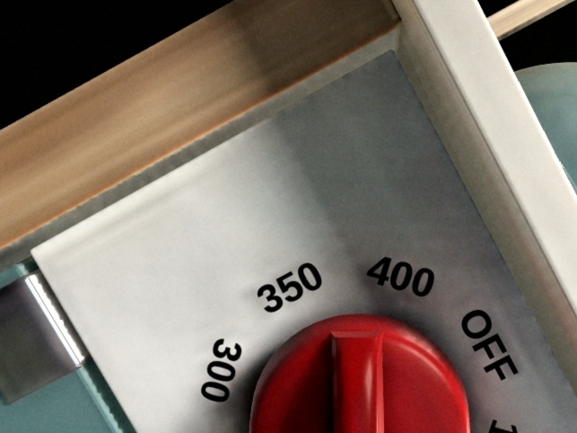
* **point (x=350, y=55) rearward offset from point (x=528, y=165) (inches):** 0.8
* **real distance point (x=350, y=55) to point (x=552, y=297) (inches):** 2.1
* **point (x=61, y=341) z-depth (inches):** 5.2
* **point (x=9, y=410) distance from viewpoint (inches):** 5.3
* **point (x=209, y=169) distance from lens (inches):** 4.9
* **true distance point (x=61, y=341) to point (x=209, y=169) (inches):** 1.6
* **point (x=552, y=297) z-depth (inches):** 4.6
